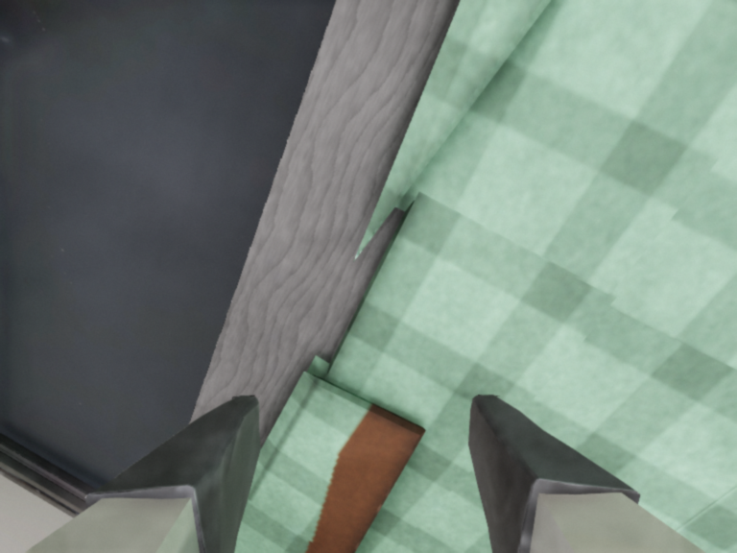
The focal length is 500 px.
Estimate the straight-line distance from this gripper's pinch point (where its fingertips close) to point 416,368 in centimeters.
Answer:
7.7

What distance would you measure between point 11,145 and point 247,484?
11.96 inches

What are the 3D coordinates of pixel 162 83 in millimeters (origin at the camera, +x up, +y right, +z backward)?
(94, -100, -244)

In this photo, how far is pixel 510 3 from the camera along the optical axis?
4.20 inches

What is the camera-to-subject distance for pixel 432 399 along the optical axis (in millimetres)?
164

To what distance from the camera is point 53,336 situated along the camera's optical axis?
355 mm

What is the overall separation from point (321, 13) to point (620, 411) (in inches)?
7.32

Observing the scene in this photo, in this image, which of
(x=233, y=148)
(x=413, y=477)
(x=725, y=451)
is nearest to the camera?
(x=725, y=451)

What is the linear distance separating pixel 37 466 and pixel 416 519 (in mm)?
391

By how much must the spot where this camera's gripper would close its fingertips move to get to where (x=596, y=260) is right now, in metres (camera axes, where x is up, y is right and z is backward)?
(0.030, 0.059, -0.043)

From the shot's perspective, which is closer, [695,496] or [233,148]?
[695,496]

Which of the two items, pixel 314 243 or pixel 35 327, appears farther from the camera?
pixel 35 327

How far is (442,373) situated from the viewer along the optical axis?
158 millimetres

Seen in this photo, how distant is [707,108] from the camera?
0.11 meters

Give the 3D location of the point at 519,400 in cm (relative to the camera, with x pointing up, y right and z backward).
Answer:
(-3.8, 4.7, -15.4)

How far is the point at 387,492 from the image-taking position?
0.602 ft

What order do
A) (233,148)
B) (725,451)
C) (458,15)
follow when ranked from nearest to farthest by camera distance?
(458,15), (725,451), (233,148)

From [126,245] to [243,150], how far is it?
0.11 metres

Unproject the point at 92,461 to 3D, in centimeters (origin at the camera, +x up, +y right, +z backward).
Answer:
(-15.2, -22.7, -41.1)

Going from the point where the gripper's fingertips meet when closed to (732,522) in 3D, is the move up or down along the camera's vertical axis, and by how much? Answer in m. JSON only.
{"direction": "down", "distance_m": 0.048}

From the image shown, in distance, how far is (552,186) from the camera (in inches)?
4.89

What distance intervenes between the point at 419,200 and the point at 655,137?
2.24 inches

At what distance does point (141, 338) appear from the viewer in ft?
1.08

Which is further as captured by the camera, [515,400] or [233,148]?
[233,148]

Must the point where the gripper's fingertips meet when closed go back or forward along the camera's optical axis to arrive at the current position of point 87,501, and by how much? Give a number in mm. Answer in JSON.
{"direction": "back", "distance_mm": 29}

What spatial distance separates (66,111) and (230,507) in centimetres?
27.3

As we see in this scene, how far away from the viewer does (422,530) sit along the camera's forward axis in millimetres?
193
